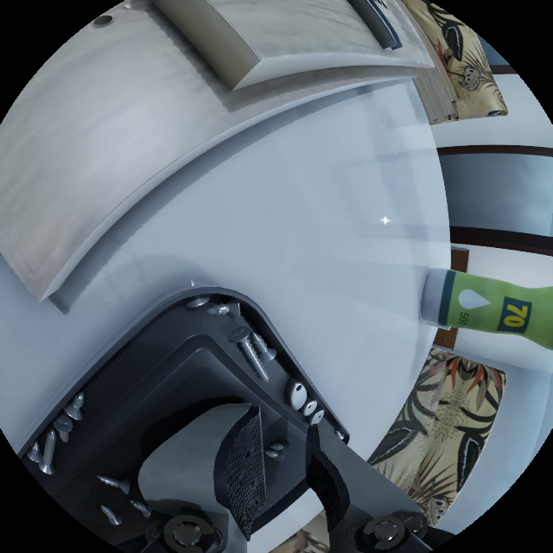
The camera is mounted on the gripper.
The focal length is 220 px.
Question: What's the camera's distance to point <461, 384>? Tell me briefly.
Answer: 30.7 cm, roughly.

Question: Between the silver cam fitting at <299, 398> and the loose screw at <236, 310>, what's closest to the camera? Tell me briefly.
Answer: The loose screw, by the look of it.

Question: Point <448, 409> further away than point <300, 298>? Answer yes or no.
Answer: yes

Question: If I drew a straight line from the loose screw at <236, 310> to the silver cam fitting at <299, 398>, how long would it be? Tell me briefly.
Answer: ~5.2 cm

